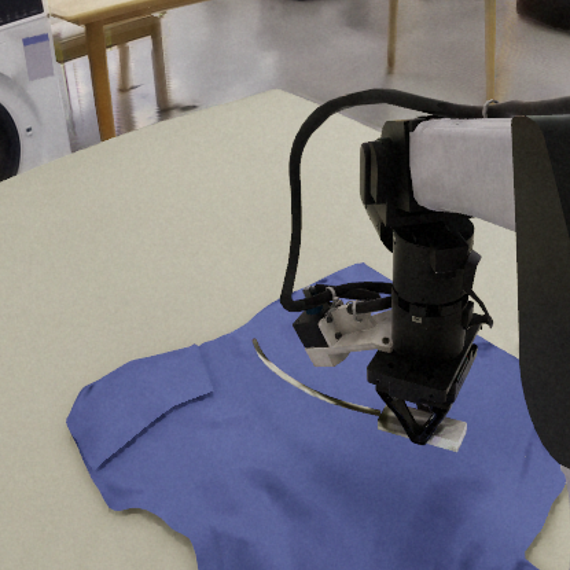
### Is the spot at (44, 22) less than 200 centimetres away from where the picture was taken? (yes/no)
Yes.

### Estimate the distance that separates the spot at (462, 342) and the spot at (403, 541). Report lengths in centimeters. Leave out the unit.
18.7

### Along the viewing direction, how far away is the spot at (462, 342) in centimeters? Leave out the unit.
52.5

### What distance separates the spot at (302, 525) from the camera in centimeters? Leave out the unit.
59.0

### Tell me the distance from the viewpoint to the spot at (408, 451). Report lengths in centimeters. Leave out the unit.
66.3

